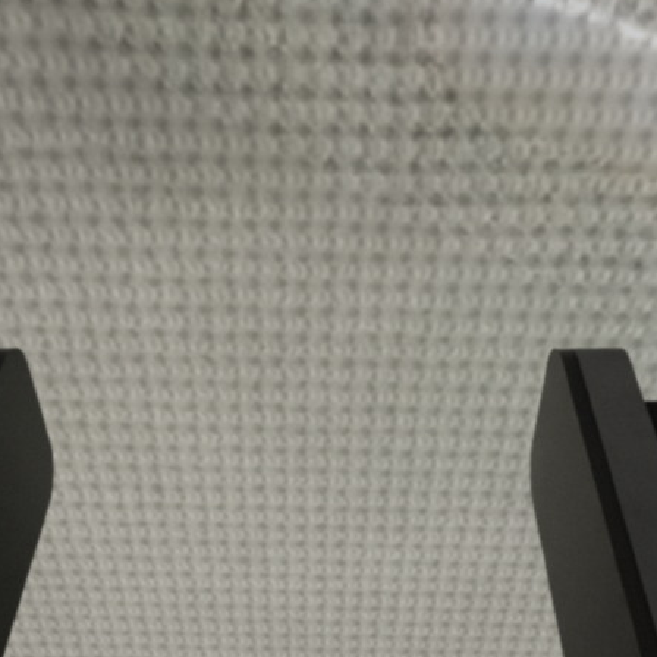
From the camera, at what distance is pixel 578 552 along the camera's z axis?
0.09 meters

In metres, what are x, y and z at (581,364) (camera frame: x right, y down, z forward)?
(0.024, 0.003, 0.094)

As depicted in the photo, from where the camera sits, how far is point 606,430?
8.8 centimetres

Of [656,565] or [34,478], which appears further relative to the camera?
[34,478]

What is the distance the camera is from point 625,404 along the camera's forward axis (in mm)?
90

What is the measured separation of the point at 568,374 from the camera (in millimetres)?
93

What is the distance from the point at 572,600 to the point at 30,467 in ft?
0.19

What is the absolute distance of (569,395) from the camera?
92 mm

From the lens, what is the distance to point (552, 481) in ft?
0.33

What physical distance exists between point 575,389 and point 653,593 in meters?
0.02

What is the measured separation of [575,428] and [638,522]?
1.2 centimetres

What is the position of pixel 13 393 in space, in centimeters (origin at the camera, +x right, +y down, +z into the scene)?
(-3.1, 0.7, 9.9)

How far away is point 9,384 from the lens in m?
0.10

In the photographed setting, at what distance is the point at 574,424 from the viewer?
0.09 metres

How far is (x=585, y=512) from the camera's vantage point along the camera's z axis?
0.09 metres

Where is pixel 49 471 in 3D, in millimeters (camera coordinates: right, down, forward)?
(-31, 16, 110)

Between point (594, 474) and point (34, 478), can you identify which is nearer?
point (594, 474)

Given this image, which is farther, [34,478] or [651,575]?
[34,478]

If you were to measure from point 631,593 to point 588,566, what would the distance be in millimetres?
11
